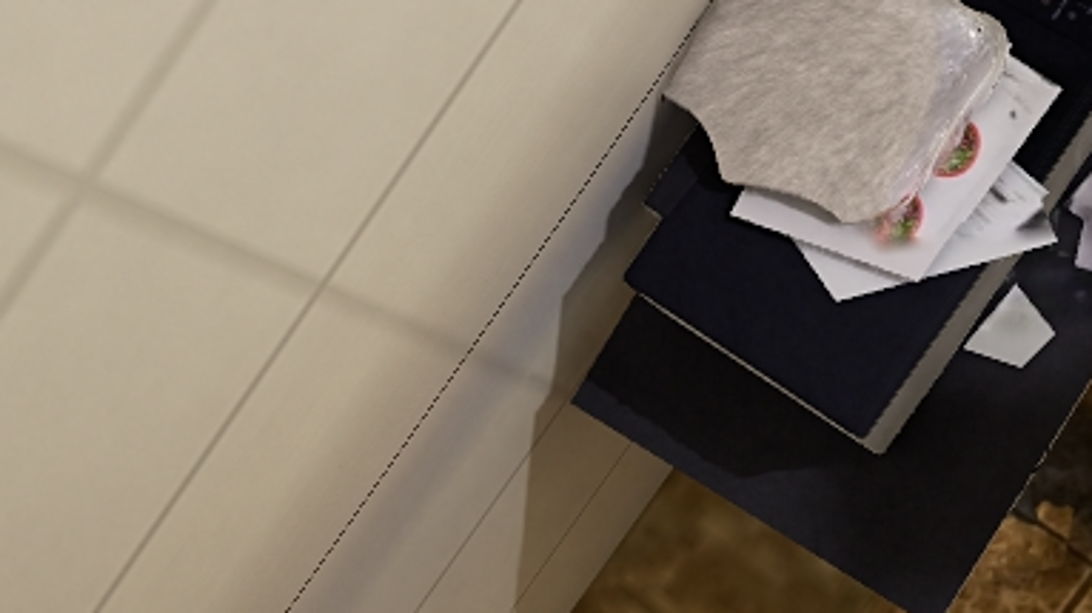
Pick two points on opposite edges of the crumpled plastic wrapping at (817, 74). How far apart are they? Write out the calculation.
True span ≈ 25.1 cm
Edge pixels: (707, 9), (948, 152)
Apparent span = √((948 − 707)² + (152 − 9)²) = 280 px
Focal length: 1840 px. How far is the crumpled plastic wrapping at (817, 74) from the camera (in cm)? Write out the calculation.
Depth = focal length × true span ÷ apparent span = 1840 × 25.1 ÷ 280 = 164.9 cm
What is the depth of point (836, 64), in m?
1.580
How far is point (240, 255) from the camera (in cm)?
124.3
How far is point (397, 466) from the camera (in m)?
1.726
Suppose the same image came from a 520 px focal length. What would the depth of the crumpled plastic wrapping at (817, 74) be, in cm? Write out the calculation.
Depth = focal length × true span ÷ apparent span = 520 × 25.1 ÷ 280 = 46.6 cm
